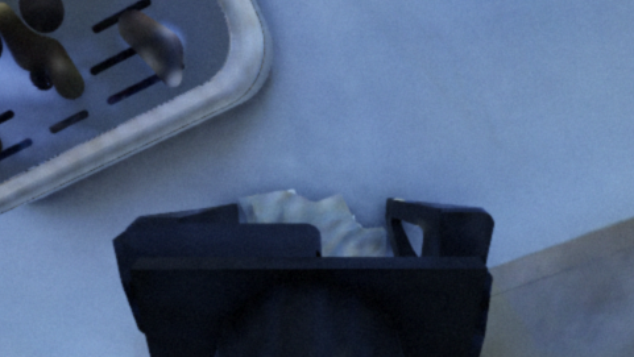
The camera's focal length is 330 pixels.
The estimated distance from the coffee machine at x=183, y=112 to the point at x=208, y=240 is 2.6 in.
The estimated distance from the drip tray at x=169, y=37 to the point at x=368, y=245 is 5.8 in.
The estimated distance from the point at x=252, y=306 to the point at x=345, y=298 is 1.0 in.
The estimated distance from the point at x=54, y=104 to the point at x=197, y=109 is 2.5 in.
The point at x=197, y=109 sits 5.9 in from the camera.
